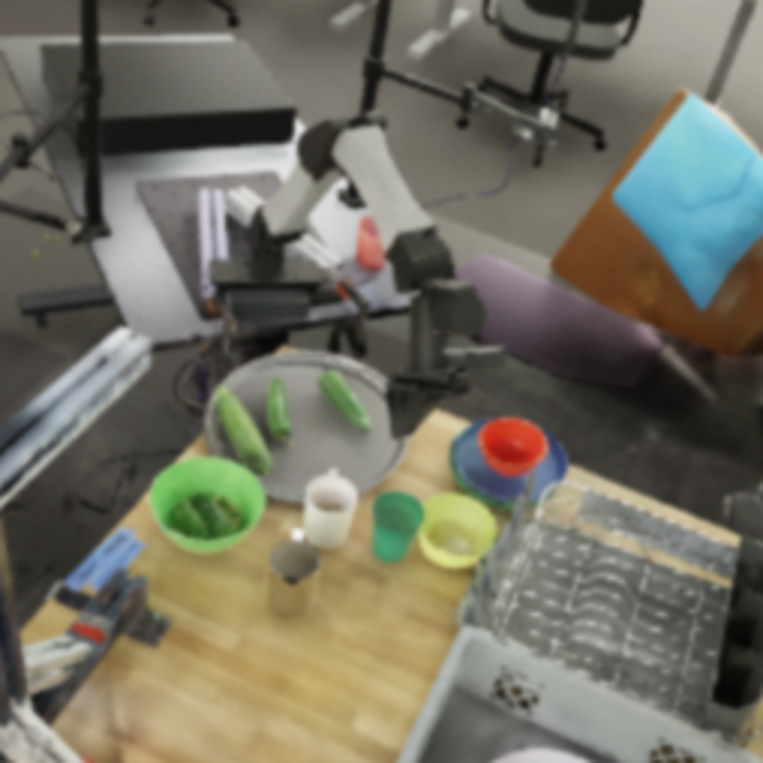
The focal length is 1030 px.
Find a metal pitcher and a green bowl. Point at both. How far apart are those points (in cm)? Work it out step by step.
Metal pitcher: at (301, 572), depth ≈ 143.1 cm
Green bowl: at (223, 476), depth ≈ 150.3 cm
Gap in the image plane ≈ 17.7 cm
Depth gap = 150.3 - 143.1 = 7.2 cm
Distance = sqrt(gap in the image plane^2 + depth gap^2) = sqrt(17.7^2 + 7.2^2) = 19.1 cm
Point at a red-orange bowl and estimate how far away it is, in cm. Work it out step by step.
Location: (521, 455)
Opposite edges: (480, 447), (545, 447)
Apparent size = 545 - 480 = 65 px
Physical size ≈ 10.5 cm
Depth = focal length * physical size / apparent size = 1030 * 10.5 / 65 = 166.4 cm
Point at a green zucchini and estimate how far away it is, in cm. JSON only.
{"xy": [232, 419], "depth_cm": 159.9}
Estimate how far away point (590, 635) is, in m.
1.428
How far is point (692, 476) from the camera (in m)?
2.905
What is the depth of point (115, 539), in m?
1.438
